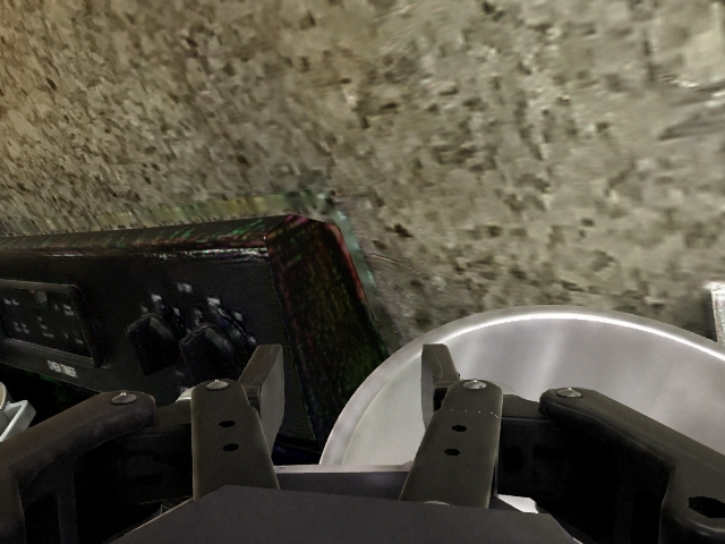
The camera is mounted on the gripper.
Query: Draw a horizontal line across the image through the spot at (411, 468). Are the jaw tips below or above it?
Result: Above.
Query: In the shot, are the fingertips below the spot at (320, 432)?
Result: No.
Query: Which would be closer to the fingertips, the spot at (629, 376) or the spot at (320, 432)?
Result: The spot at (629, 376).
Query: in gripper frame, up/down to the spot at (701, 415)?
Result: 0.045 metres down.
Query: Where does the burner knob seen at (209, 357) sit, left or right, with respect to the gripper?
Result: Left.
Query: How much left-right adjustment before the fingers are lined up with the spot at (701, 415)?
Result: 0.148 metres to the right.
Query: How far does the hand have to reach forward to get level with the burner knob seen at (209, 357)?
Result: 0.232 metres.
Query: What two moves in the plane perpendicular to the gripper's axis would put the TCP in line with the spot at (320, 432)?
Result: 0.025 metres to the left; 0.116 metres down.
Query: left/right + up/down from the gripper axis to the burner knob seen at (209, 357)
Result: 0.101 metres to the left; 0.068 metres down.
